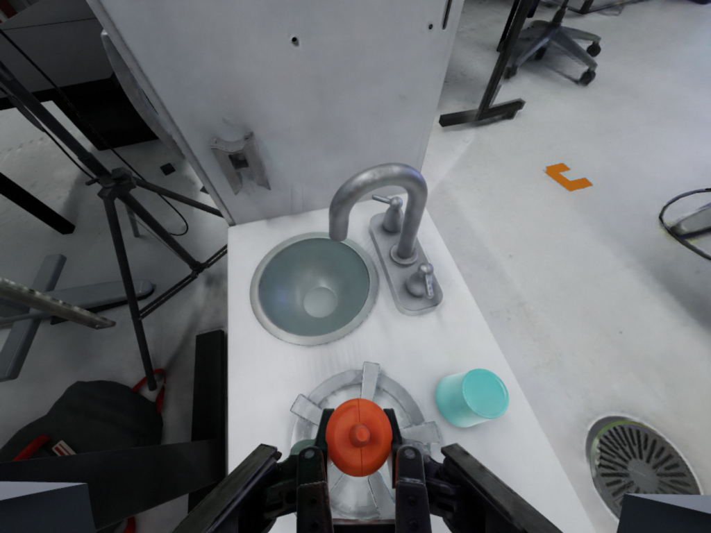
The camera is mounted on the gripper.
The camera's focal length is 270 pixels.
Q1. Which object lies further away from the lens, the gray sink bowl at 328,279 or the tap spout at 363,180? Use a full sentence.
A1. Comparing the gray sink bowl at 328,279 with the tap spout at 363,180, the object at greater depth is the gray sink bowl.

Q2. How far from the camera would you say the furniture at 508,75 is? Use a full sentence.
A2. The furniture at 508,75 sits 150.8 centimetres from the camera.

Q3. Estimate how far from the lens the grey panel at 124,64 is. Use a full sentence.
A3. The grey panel at 124,64 is at a depth of 24.3 centimetres.

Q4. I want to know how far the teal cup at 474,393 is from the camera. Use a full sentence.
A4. The scene depth at the teal cup at 474,393 is 22.0 centimetres.

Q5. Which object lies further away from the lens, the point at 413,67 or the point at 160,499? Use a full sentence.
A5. In terms of distance to the camera, between the point at 413,67 and the point at 160,499 the larger belongs to the point at 160,499.

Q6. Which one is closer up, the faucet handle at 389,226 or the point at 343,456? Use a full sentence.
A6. From the camera's viewpoint, the closer of the faucet handle at 389,226 and the point at 343,456 is the point at 343,456.

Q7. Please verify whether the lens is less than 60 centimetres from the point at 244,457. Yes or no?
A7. Yes.

